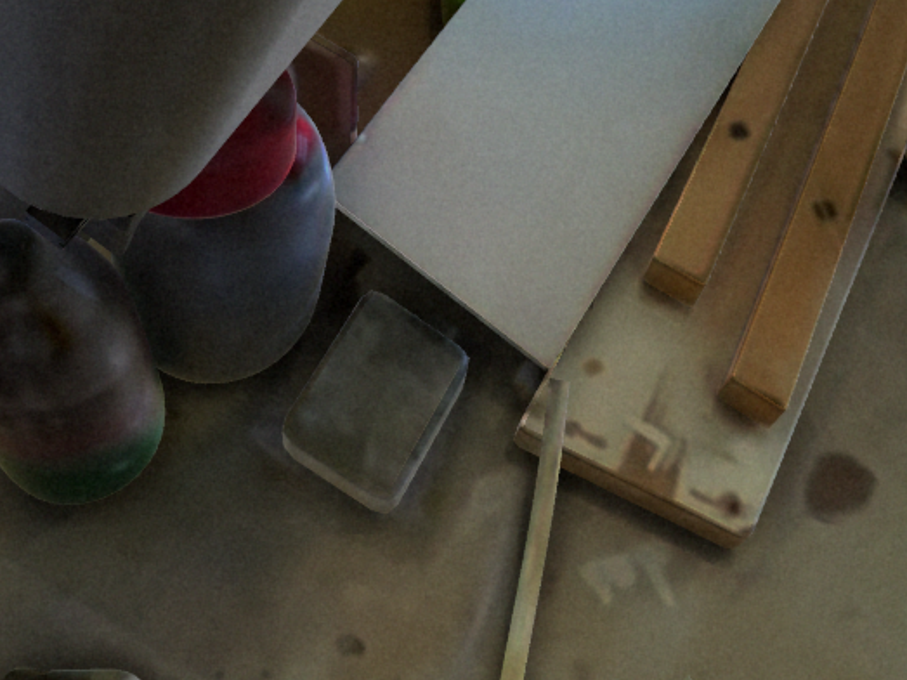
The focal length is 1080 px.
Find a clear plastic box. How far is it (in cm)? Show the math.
Pixel: (387, 373)
Edge pixels: (327, 482), (428, 324)
Apparent size = sqrt((428 - 327)^2 + (482 - 324)^2) = 188 px
Physical size: about 6.0 cm
Depth = focal length * physical size / apparent size = 1080 * 6.0 / 188 = 34.5 cm
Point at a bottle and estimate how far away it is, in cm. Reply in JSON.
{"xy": [85, 417], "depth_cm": 29.7}
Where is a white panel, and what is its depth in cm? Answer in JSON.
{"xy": [593, 94], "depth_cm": 38.3}
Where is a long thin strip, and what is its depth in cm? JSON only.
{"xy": [533, 559], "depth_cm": 32.7}
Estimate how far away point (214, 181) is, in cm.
26.2
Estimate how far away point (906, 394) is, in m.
0.371
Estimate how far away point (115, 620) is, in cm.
32.5
